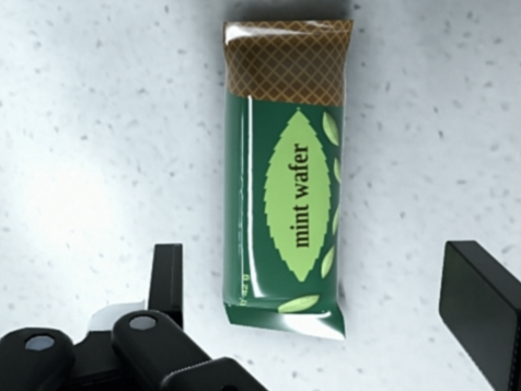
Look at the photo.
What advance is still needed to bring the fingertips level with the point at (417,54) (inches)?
The point at (417,54): 3 inches.
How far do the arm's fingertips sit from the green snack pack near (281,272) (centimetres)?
Approximately 7 centimetres.
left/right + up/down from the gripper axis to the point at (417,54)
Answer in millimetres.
Shift 53 millimetres to the right and 46 millimetres up.
